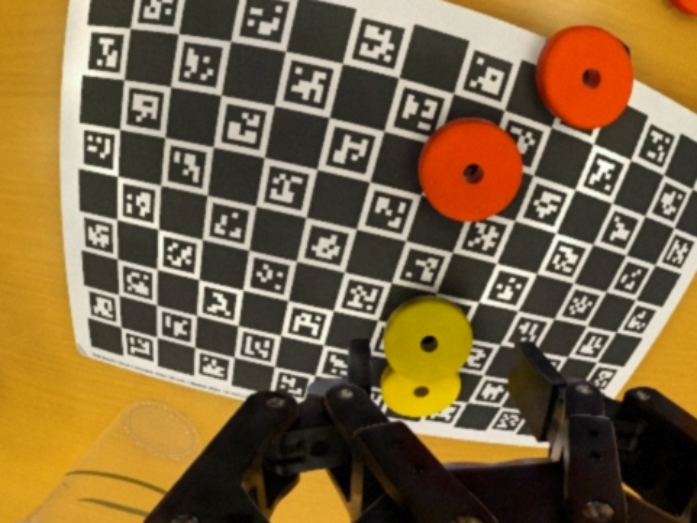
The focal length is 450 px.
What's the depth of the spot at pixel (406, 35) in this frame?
about 0.139 m
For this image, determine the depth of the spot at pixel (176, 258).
about 0.184 m
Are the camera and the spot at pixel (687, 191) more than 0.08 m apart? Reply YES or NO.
YES
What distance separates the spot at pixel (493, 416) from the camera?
about 0.227 m
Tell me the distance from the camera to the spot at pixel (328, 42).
about 0.141 m
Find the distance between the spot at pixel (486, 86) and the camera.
about 0.147 m
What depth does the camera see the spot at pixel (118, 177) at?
about 0.166 m
